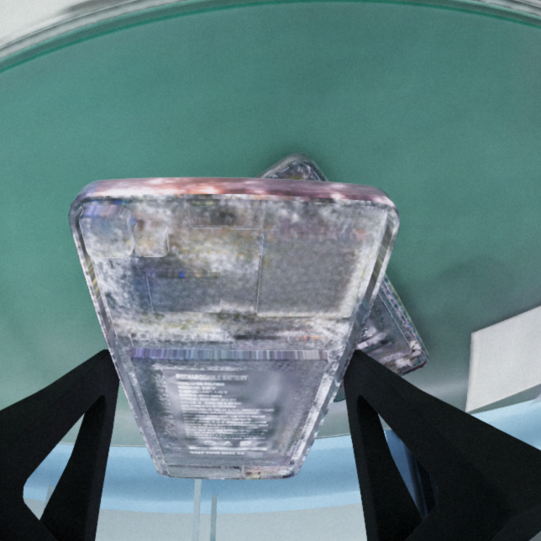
From the camera's viewpoint, is the white sheet seen at [495, 350] closer in than the phone seen at [208, 366]? Answer in JSON. Answer: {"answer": false}
In this picture, how far from the camera is the spot at pixel [498, 488], in centimetres? Answer in JSON. Answer: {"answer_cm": 4.4}
Is the spot at pixel [321, 244] at a shallower depth than the spot at pixel [519, 381]? Answer in JSON. Answer: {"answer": true}
The spot at pixel [372, 513] is less than 20 cm from camera, true? Answer in JSON. Answer: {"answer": true}
Could you work out the distance between the white sheet seen at [495, 350] and the spot at pixel [498, 488], in centimetres? Answer in JSON. Answer: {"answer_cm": 22.7}
Depth estimate for the spot at pixel [88, 401], please. (Unit: centimetres) Answer in JSON. Answer: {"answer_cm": 8.6}
